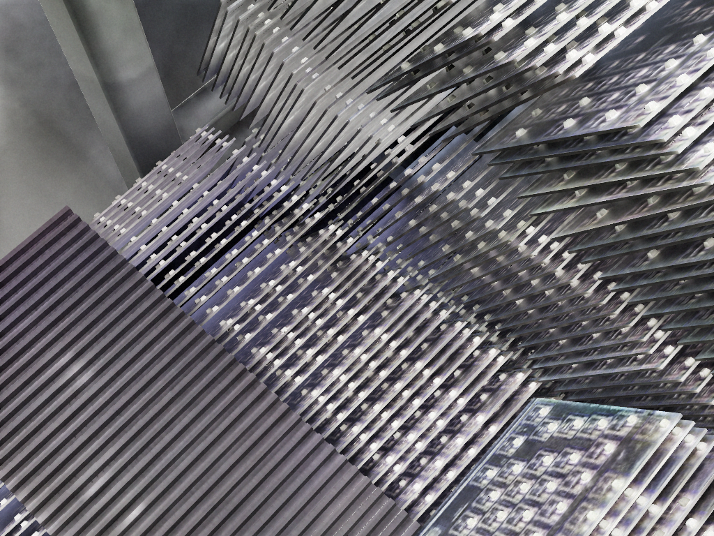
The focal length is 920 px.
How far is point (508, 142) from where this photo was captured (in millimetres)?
434

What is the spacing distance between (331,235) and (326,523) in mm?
211

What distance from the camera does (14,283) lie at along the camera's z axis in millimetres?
584

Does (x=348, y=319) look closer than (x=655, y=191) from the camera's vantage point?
No

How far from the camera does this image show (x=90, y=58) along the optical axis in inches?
28.89

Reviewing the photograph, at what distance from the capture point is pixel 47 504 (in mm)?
524

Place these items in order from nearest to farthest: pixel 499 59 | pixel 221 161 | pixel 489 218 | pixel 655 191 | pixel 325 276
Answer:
pixel 655 191
pixel 499 59
pixel 489 218
pixel 325 276
pixel 221 161

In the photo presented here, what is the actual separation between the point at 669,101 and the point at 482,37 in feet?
0.275

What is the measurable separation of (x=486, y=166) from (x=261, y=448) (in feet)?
0.675

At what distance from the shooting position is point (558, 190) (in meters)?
0.413

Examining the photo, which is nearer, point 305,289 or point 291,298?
point 291,298

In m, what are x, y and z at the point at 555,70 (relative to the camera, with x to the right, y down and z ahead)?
(0.077, -0.076, 0.353)

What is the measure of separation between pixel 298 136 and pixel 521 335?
0.610 ft

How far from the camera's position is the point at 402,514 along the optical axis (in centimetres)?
51.1

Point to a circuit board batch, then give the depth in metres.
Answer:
(512, 46), 0.393 metres

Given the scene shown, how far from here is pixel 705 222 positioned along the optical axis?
339 millimetres

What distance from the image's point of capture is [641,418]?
1.458ft

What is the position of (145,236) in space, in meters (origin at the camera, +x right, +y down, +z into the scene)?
(-0.152, -0.022, 0.657)
